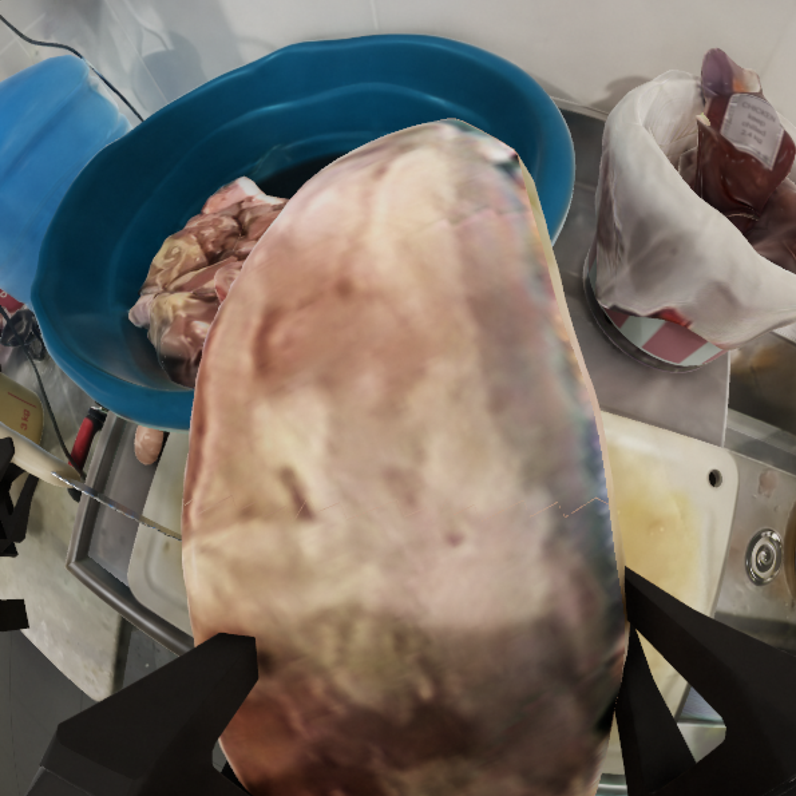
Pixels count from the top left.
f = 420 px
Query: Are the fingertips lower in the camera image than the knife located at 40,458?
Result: Yes.
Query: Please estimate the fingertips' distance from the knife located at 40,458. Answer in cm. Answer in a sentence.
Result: The distance separating the knife located at 40,458 from the fingertips is 29.5 centimeters.
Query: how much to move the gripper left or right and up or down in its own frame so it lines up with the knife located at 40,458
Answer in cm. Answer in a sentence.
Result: The in-plane displacement from the gripper axis to the knife located at 40,458 amounts to 27.8 centimeters left and 2.4 centimeters down.
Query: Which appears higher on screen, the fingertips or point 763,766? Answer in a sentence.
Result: In the photo, the fingertips appear higher than point 763,766.
